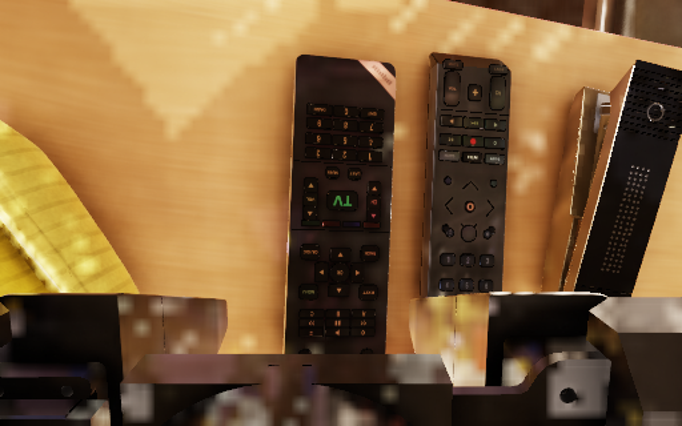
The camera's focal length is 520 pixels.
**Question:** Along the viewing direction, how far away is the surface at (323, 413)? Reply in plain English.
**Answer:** The depth is 0.069m.

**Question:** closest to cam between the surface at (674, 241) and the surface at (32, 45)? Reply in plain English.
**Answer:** The surface at (32, 45) is nearer.

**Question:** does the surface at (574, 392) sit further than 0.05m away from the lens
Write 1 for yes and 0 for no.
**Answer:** 1

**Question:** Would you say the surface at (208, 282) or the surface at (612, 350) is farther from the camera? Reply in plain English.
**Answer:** The surface at (208, 282) is more distant.

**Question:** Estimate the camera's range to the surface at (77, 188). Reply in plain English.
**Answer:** Approximately 0.268m.

